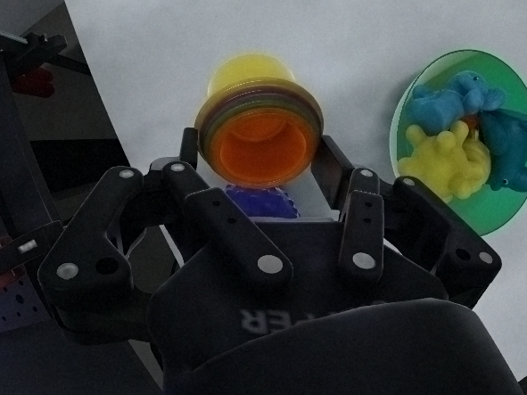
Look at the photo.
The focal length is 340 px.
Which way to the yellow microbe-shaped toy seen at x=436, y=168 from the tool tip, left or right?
Right
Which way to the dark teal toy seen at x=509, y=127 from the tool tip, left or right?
Right
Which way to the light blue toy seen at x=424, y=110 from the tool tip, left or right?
Right
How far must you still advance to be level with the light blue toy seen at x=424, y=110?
Approximately 0.050 m
